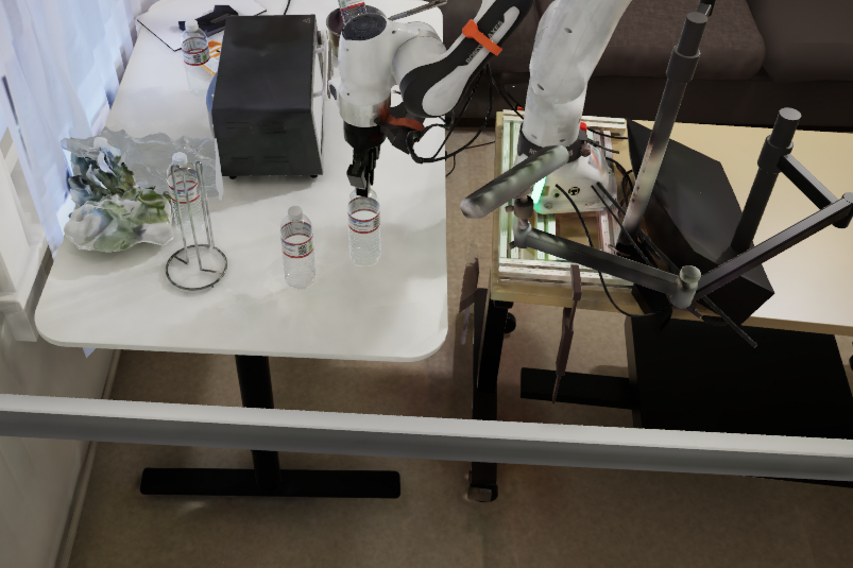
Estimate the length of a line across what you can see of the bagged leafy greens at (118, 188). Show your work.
Physical span ≈ 22.0 cm
Opposite edges: (118, 148), (118, 250)
Span in pixels = 250 - 148 = 102 px
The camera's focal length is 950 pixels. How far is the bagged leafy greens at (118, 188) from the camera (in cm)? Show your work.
Distance from the camera = focal length * physical span / span in pixels = 950 * 22.0 / 102 = 204.9 cm
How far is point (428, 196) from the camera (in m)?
2.049
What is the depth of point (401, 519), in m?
2.330
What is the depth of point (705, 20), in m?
1.479
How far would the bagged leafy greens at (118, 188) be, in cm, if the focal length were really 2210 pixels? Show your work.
Distance from the camera = focal length * physical span / span in pixels = 2210 * 22.0 / 102 = 476.7 cm
